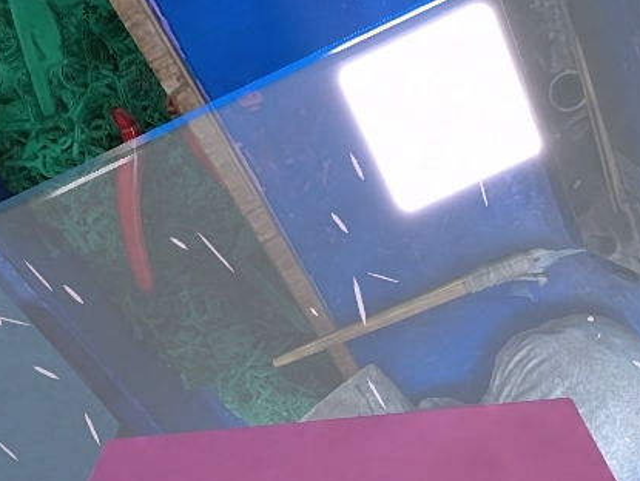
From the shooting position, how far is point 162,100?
352mm

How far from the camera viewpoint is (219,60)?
23.5 cm

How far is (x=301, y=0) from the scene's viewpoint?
0.749ft

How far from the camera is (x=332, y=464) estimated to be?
0.266 ft

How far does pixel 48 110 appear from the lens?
1.150 feet

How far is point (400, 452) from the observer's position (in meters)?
0.082

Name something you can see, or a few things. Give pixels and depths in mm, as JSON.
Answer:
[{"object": "tangled green scrap", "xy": [56, 156], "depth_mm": 357}]
